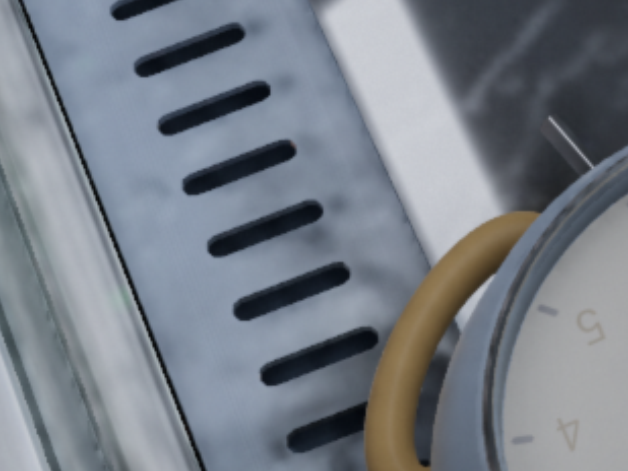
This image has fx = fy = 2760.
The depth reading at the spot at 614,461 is 315 millimetres.
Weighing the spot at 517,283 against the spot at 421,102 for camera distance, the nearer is the spot at 517,283.
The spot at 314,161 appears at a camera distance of 393 millimetres.
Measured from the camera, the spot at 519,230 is 347 millimetres away.
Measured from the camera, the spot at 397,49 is 398 millimetres away.
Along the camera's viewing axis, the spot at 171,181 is 394 millimetres out.
